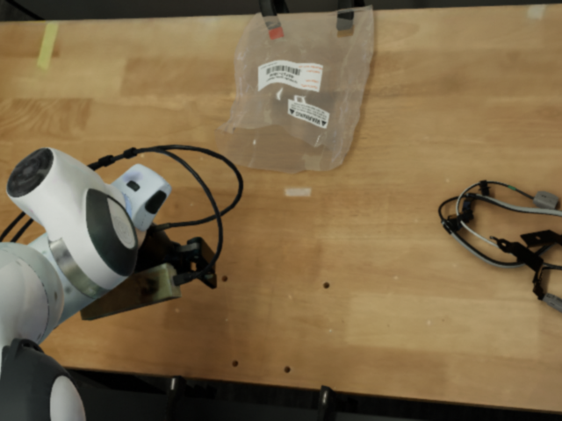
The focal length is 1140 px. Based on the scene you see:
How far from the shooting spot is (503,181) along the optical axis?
1.617m

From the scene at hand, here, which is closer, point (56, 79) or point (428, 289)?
point (428, 289)

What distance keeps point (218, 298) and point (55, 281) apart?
2.134 ft

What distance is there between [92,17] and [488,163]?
130.4cm

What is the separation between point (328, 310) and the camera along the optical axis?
5.359 ft

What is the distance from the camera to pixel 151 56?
6.214 feet

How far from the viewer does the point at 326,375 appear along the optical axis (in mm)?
1600

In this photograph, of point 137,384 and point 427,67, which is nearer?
point 427,67

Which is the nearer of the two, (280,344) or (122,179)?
(122,179)

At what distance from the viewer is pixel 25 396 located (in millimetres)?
872

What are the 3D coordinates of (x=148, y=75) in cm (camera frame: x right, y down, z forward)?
(-21.9, -22.3, 188.2)

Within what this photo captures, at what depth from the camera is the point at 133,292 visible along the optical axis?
1374 millimetres

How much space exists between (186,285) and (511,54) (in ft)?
1.952

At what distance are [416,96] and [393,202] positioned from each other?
172 millimetres

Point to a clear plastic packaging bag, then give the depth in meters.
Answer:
(313,106), 1.666 meters

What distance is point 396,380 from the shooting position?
156.6cm

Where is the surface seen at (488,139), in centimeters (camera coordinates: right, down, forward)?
(30.1, -10.4, 164.7)

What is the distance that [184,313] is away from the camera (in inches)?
67.17
